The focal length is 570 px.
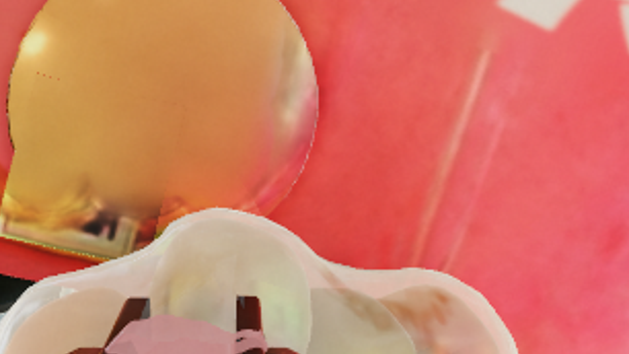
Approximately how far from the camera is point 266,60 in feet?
0.975

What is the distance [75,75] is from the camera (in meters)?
0.276

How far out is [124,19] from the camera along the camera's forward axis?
278 mm

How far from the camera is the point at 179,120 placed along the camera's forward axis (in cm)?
29.1

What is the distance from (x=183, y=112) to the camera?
11.47 inches

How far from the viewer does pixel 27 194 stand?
0.911 ft

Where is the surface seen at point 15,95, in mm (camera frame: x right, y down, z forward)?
(-152, -42, 270)

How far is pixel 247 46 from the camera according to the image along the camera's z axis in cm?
29.4

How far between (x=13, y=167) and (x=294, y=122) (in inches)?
5.88

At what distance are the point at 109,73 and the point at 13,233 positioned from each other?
9.9 centimetres

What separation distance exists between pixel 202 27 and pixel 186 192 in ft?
0.281

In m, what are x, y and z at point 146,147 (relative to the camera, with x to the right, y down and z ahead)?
(-0.089, -0.016, 0.289)

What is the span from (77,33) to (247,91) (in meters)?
0.091

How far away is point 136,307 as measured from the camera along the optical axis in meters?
0.146

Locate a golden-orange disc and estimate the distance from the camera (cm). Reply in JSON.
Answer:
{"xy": [128, 116], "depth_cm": 28.5}

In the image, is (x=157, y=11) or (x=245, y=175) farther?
(x=245, y=175)
